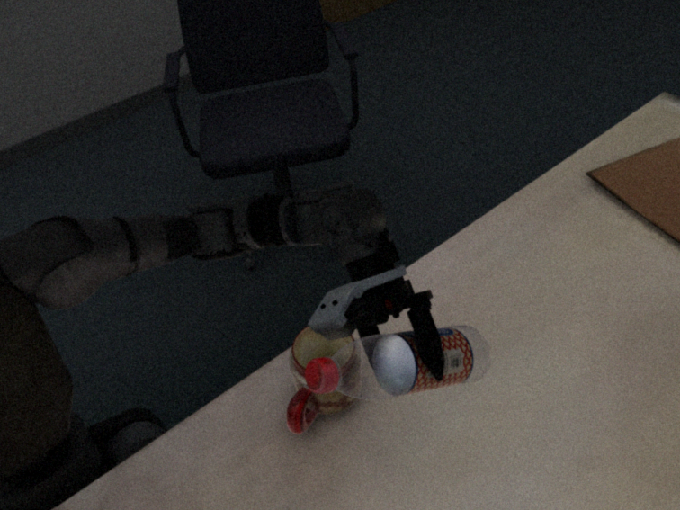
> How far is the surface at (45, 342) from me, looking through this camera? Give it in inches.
23in from the camera.
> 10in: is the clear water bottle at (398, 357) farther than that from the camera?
yes
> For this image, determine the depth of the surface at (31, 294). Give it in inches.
The surface at (31, 294) sits about 21in away.
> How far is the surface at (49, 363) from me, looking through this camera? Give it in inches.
Somewhere near 23in.
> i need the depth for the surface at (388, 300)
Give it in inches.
Depth: 23in.
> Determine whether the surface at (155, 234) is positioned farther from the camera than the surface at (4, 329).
yes
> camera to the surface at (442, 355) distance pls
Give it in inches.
23in.
